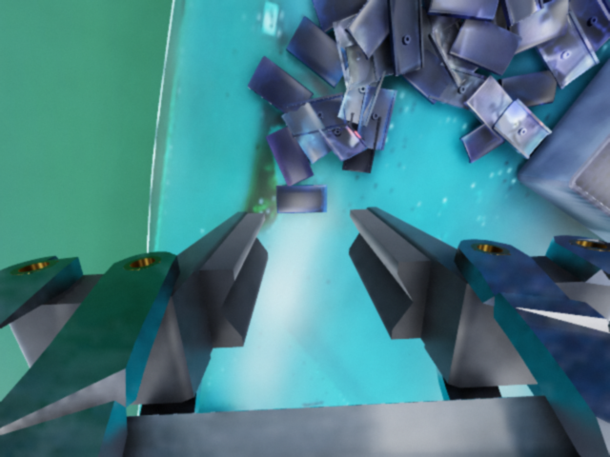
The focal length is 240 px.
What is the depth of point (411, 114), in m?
0.123
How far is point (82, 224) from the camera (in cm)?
13.5
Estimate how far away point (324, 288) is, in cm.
15.3
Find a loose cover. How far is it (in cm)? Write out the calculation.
Pixel: (316, 203)
Edges: (276, 198), (326, 198)
Size in the image = 326 − 276 = 50 px
Actual size ≈ 2.7 cm
Distance = focal length × actual size ÷ size in the image = 240 × 2.7 ÷ 50 = 13.0 cm
